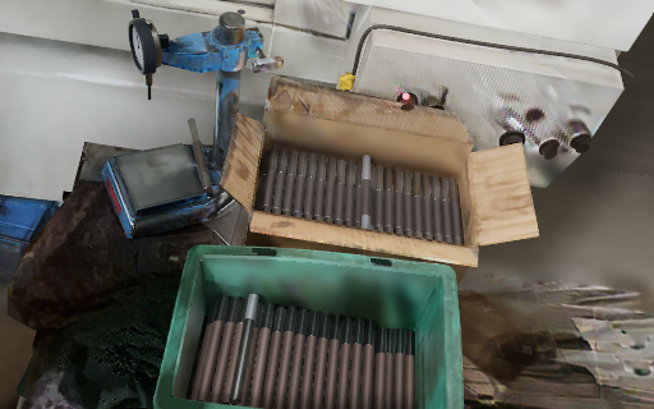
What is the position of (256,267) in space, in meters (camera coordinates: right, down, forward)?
(-0.080, 0.071, 0.786)

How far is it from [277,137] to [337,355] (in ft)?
1.039

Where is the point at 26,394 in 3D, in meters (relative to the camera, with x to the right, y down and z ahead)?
(-0.327, 0.206, 0.758)

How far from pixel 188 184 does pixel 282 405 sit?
0.338 meters

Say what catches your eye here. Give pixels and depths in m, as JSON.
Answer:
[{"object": "steel rod", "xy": [249, 316], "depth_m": 0.786}, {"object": "brown cloth", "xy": [76, 260], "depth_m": 0.861}, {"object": "metal rod", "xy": [307, 393], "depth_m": 0.752}, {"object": "blue dial gauge stand", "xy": [147, 208], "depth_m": 0.899}]

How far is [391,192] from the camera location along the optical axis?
0.939m

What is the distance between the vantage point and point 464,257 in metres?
0.824

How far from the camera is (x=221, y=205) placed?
96.2 centimetres

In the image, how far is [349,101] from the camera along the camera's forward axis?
900 millimetres

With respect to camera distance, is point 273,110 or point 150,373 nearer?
point 150,373

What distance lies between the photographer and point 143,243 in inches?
35.19

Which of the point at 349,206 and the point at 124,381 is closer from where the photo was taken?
the point at 124,381

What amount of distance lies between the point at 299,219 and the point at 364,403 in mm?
230

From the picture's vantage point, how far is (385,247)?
31.53 inches

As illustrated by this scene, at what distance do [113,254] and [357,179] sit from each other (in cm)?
33.2

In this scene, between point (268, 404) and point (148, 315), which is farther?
point (148, 315)

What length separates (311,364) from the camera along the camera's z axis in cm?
77.4

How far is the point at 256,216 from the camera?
32.36 inches
